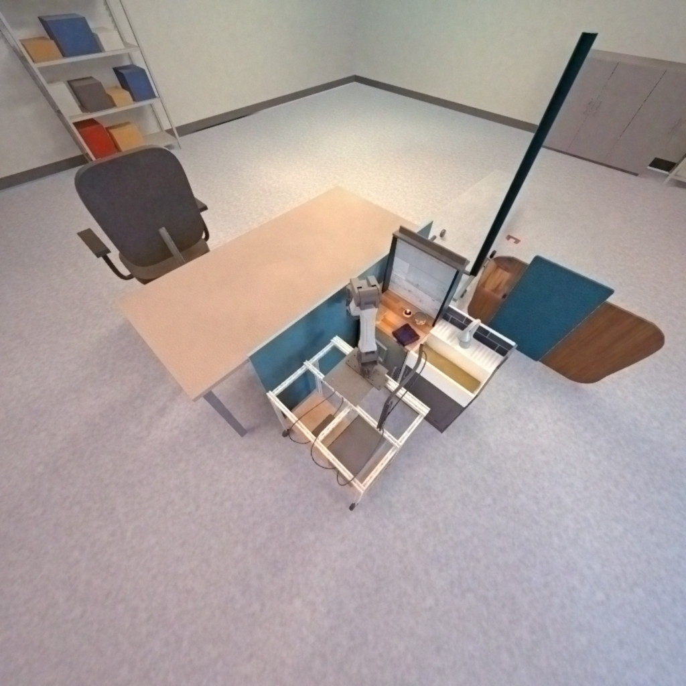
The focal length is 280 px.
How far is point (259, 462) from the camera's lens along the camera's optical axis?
1544 millimetres

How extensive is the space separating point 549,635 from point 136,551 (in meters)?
1.838

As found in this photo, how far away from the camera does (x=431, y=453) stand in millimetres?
1580

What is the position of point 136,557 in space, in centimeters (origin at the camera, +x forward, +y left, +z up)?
(130.7, 95.2, -98.9)

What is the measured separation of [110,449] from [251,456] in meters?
0.791

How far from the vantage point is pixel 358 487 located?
3.262ft

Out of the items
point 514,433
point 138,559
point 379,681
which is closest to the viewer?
point 379,681

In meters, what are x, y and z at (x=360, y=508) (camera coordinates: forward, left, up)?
(1.424, -0.086, -0.835)

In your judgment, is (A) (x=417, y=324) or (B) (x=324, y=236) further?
(B) (x=324, y=236)

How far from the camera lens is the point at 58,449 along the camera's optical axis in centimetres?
157.6

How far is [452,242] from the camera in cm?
267.1

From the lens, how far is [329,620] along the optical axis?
119.1 centimetres

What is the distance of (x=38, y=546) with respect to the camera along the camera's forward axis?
1325 mm

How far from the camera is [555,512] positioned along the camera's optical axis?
1.423m

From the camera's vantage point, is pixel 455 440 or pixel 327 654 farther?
pixel 455 440

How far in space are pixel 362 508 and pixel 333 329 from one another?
920 millimetres

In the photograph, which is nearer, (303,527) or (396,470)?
(303,527)

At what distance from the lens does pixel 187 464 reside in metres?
1.536

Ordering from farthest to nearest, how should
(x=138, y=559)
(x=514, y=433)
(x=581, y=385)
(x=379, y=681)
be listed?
(x=581, y=385)
(x=514, y=433)
(x=138, y=559)
(x=379, y=681)

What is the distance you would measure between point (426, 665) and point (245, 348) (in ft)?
4.770

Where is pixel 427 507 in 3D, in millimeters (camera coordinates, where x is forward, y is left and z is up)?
(1430, -425, -832)

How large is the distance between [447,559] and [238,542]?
0.979 m

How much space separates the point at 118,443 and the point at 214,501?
67.2 centimetres
